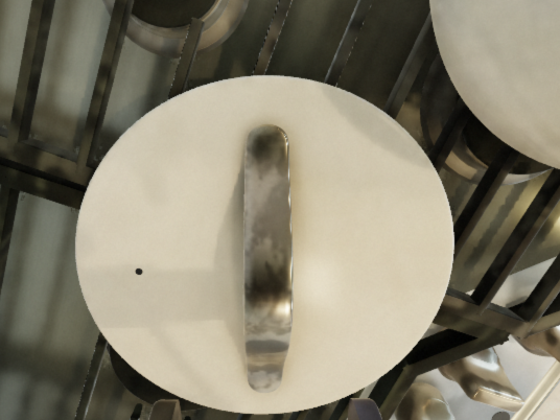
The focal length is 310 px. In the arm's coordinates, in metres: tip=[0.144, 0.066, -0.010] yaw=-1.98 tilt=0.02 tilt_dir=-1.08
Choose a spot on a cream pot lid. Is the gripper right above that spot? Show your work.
Cream pot lid: pixel (252, 284)
Spot straight below the gripper: (261, 321)
Offset right in the image ≈ -0.003 m
Offset up in the image ≈ 0.018 m
Image right, in the arm's axes = (cos(yaw), sin(yaw)) = (cos(-1.98), sin(-1.98)) = (-0.398, -0.917)
Image up, in the arm's axes = (-sin(yaw), cos(yaw)) = (0.917, -0.398)
Move = offset right · image right + offset up · image up = -0.003 · (-0.398, -0.917) + 0.018 · (0.917, -0.398) = (0.018, -0.004) m
Target = tip + move = (0.144, 0.066) + (0.018, -0.004) = (0.162, 0.062) m
Length of the move = √(0.018² + (-0.004)²) = 0.018 m
Lined up (within 0.02 m)? 0.018 < 0.02, so yes
